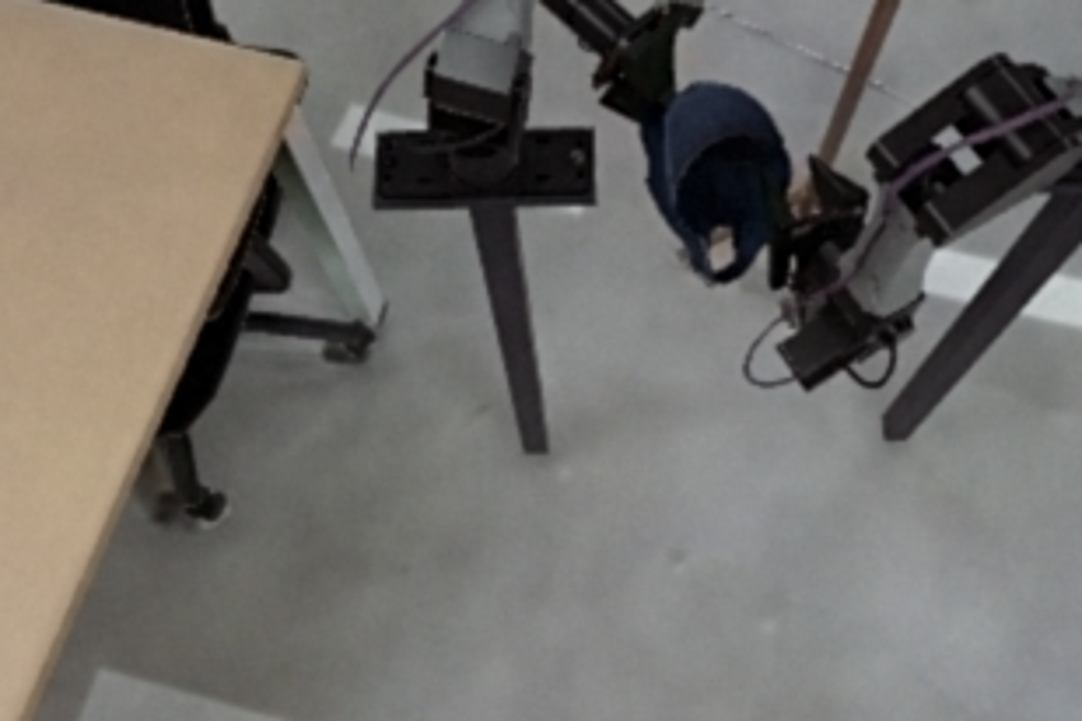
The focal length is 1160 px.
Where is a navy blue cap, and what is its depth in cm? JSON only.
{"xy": [709, 152], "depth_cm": 125.8}
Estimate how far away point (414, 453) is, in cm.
198.5
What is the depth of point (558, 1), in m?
1.214
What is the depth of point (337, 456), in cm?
197.8
